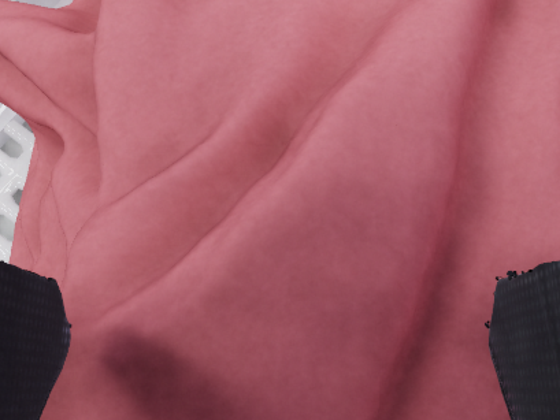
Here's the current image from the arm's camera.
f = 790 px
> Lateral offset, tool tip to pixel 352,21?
Close to 13 millimeters right.
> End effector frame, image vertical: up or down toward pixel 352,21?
Go up to aim at pixel 352,21.
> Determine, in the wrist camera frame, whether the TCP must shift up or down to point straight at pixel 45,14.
Up in the wrist-cam view.
